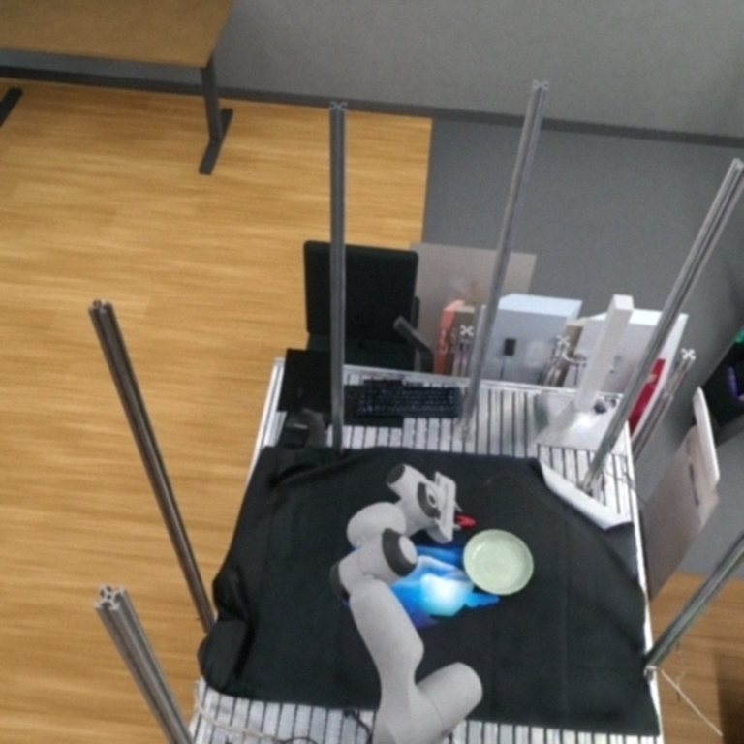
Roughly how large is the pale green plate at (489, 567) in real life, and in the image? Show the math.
Actual span: about 19.9 cm
Edges: (463, 561), (531, 561)
Apparent span = 531 - 463 = 68 px
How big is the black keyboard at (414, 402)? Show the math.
Actual span: about 34.4 cm
Edges: (358, 402), (462, 402)
Apparent span = 462 - 358 = 104 px
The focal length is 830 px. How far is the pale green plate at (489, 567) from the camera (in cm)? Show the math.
Depth = focal length * actual span / apparent span = 830 * 19.9 / 68 = 242.9 cm
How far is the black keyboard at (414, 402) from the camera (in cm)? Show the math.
Depth = focal length * actual span / apparent span = 830 * 34.4 / 104 = 274.5 cm
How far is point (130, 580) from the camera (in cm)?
312.5
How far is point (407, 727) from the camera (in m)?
1.73
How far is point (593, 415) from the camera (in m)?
2.75
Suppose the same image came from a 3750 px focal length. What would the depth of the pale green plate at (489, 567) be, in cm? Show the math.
Depth = focal length * actual span / apparent span = 3750 * 19.9 / 68 = 1097.4 cm
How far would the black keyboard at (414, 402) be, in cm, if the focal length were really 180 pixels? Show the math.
Depth = focal length * actual span / apparent span = 180 * 34.4 / 104 = 59.5 cm
